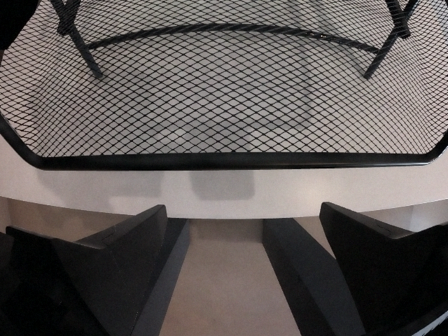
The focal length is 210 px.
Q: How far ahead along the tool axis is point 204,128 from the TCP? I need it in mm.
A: About 86 mm, forward only.
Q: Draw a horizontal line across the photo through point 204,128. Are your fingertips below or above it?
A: In the photo, the fingertips are below point 204,128.
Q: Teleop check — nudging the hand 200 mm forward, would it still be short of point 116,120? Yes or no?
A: No.
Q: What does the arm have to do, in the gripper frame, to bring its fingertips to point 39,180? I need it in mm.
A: Move 243 mm left, 14 mm down and 70 mm forward.
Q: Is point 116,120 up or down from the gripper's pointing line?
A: In the tool frame, the vertical direction toward point 116,120 is up.
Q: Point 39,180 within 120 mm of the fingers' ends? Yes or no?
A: No.
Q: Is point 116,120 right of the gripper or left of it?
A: Left, that's it.
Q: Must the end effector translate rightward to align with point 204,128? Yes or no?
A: No.
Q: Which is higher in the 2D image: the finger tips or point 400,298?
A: The finger tips are higher in the 2D image.
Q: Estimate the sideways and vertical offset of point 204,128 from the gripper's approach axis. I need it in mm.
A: It's 30 mm left and 35 mm up.
